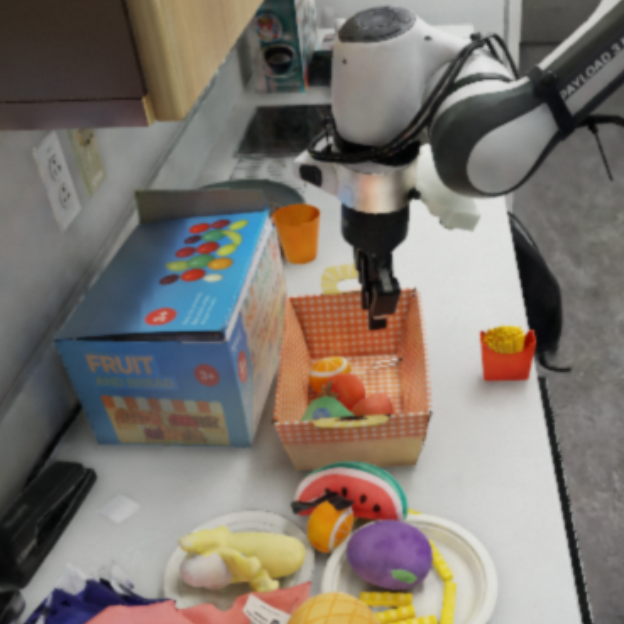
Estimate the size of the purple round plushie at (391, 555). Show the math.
Real size ≈ 8.7 cm
Edge pixels: (346, 555), (432, 555)
Size in pixels = 432 - 346 = 86 px
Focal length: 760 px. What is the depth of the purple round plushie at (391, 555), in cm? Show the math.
Depth = focal length · real size / size in pixels = 760 · 8.7 / 86 = 76.9 cm
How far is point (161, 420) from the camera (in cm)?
93.7
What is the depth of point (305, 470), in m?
0.926
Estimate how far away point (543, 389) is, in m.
1.129
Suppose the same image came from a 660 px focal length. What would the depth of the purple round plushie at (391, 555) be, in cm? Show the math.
Depth = focal length · real size / size in pixels = 660 · 8.7 / 86 = 66.8 cm
